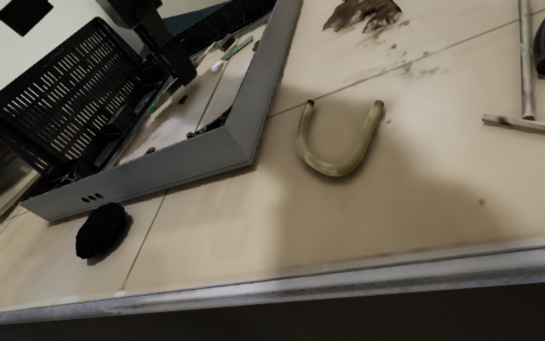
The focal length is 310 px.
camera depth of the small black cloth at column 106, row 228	0.280m
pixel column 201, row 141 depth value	0.244m
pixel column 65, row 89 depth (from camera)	0.466m
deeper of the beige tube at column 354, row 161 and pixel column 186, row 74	Pixel column 186, row 74
